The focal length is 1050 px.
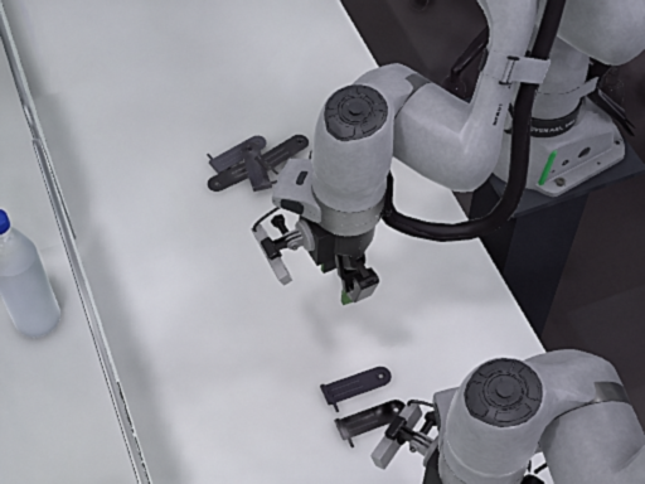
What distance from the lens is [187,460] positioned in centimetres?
139.2

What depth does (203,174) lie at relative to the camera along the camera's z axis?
5.477 ft

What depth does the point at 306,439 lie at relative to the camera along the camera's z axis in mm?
1410

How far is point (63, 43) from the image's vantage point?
1837mm

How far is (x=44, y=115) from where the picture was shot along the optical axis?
174.1 centimetres

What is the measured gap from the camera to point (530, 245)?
181.9 cm

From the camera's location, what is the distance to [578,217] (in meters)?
1.808

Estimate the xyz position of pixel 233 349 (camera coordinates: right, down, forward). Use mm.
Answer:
(-125, 152, 1488)

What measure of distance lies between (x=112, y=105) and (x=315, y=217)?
651 mm

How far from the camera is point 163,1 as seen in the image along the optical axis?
189.7cm

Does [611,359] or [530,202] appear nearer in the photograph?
[530,202]

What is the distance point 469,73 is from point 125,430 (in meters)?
1.917

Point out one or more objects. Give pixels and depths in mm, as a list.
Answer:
- blue capped bottle (28,289): 1404 mm

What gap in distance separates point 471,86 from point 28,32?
50.64 inches

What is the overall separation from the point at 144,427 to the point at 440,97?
0.604 metres

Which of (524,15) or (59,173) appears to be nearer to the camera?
(524,15)

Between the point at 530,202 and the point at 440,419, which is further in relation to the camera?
the point at 530,202

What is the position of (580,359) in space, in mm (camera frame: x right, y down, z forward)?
(247, 113, 1013)
